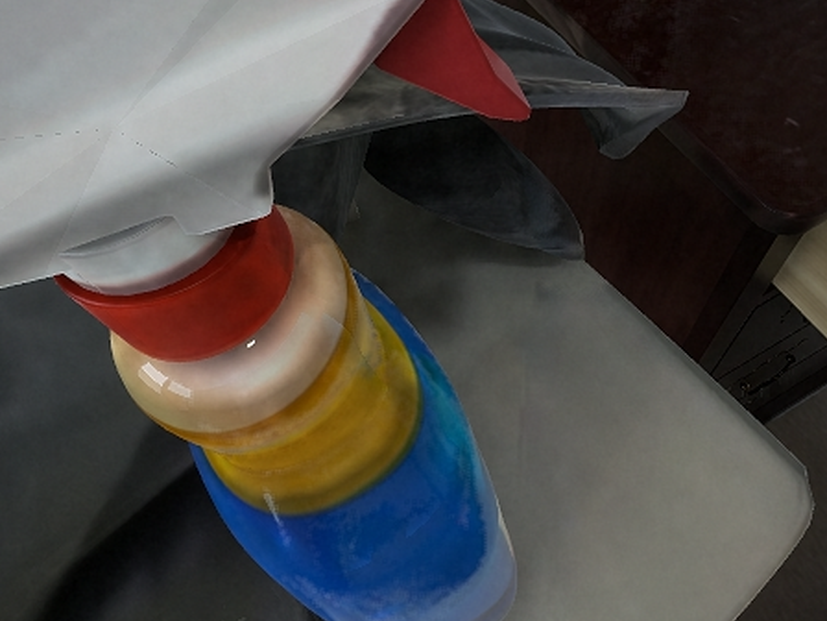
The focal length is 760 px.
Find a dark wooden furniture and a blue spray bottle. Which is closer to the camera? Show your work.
Dark wooden furniture: pixel (770, 363), depth ≈ 79.1 cm
Blue spray bottle: pixel (412, 499), depth ≈ 15.7 cm
Depths: 15.7 < 79.1
Closer to the camera: blue spray bottle
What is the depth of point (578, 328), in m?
0.329
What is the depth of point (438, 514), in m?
0.160
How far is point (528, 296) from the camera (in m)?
0.338
